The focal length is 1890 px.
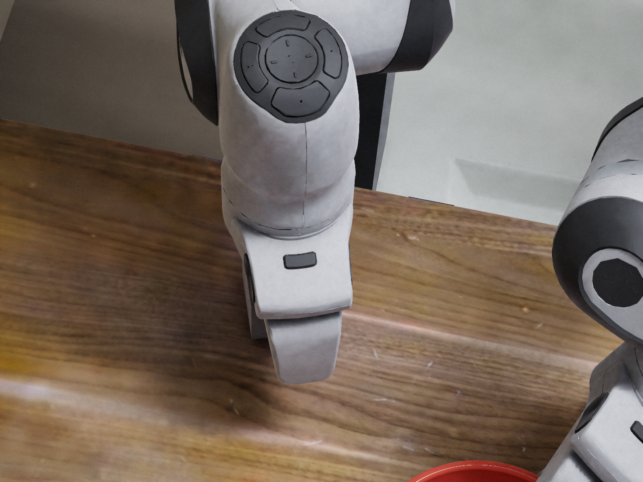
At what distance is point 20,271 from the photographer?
1.41 metres

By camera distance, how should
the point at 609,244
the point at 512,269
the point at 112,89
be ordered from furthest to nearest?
the point at 112,89 → the point at 512,269 → the point at 609,244

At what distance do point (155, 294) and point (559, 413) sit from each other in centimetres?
31.0

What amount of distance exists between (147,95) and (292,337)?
1.31 meters

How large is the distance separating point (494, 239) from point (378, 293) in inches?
3.98

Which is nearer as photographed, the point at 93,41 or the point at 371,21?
the point at 371,21

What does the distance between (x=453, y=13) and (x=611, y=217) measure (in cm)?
20.1

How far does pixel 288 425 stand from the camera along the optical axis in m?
1.36

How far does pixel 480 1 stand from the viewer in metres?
2.16

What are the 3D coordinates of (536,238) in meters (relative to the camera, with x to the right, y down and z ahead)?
(0.164, -0.002, 1.440)

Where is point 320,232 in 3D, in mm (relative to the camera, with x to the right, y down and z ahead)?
(-1, -5, 1227)

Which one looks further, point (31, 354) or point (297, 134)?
point (31, 354)

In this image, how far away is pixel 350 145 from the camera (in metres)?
1.17

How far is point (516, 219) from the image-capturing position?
144.8 cm

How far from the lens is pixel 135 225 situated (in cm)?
143.1

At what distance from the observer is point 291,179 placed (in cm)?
116.1

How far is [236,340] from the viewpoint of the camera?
4.550 ft

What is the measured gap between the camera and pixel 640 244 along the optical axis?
110.4 centimetres

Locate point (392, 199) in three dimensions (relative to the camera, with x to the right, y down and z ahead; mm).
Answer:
(55, -32, 1452)

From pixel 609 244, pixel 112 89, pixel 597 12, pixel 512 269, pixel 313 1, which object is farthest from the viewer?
pixel 112 89

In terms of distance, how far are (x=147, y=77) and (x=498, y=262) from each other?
3.867 feet

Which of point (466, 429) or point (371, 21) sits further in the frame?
point (466, 429)

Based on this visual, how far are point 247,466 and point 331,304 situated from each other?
177 millimetres
